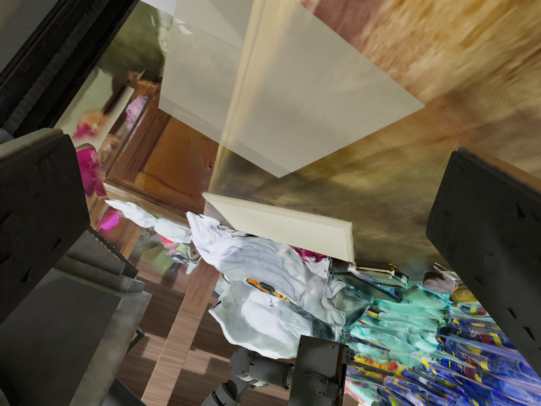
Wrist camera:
**Tell me: the spot at [496, 202] or the short mauve cylinder at [447, 282], which is nearer the camera?
[a] the short mauve cylinder at [447, 282]
[b] the spot at [496, 202]**
b

**Work out how far the spot at [44, 389] is from the camera's viewpoint.
[a] 0.189 m
[b] 0.131 m
[c] 0.271 m
[d] 0.091 m**
c

**please estimate depth for the spot at [374, 282]
[a] 1.831 m
[b] 0.490 m
[c] 1.180 m
[d] 0.760 m**
d

**what's the real distance the spot at [333, 332] to the short mauve cylinder at [447, 282]
[a] 1.362 m
[b] 0.709 m
[c] 0.369 m
[d] 0.192 m**
c

